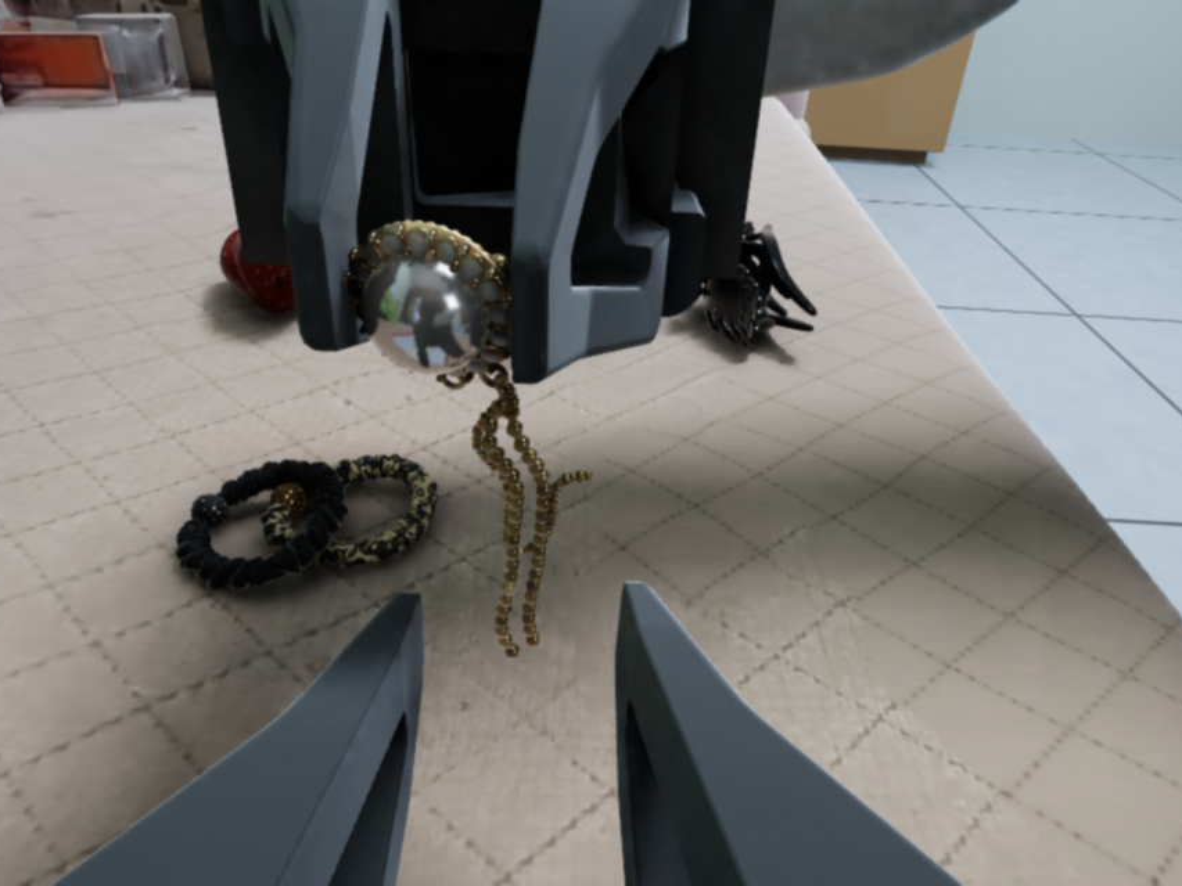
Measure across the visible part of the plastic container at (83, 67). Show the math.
Actual size: about 7.9 cm
Edges: (80, 15), (91, 106)
Apparent size = sqrt((91 - 80)^2 + (106 - 15)^2) = 92 px
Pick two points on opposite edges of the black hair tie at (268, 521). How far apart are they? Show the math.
Actual size: about 5.5 cm
Edges: (177, 546), (343, 502)
Apparent size = sqrt((343 - 177)^2 + (546 - 502)^2) = 172 px
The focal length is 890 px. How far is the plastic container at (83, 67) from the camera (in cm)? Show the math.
Distance = focal length * actual size / apparent size = 890 * 7.9 / 92 = 76.4 cm
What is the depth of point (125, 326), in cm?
44.1
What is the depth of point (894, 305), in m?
0.520
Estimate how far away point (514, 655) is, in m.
0.122
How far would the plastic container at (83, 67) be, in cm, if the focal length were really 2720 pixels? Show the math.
Distance = focal length * actual size / apparent size = 2720 * 7.9 / 92 = 233.6 cm
